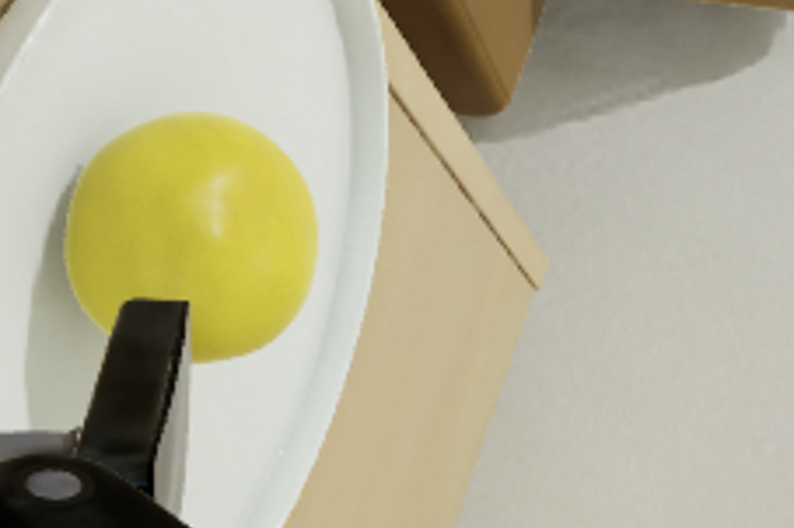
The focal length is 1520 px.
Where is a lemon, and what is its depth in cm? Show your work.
Pixel: (141, 204)
Edges: (66, 237), (317, 237)
Size in pixels = 317 - 66 = 251 px
True size ≈ 6.7 cm
Distance = focal length × true size / size in pixels = 1520 × 6.7 / 251 = 40.6 cm
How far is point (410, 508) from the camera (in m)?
0.78
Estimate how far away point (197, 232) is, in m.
0.38
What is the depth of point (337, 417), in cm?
64.9
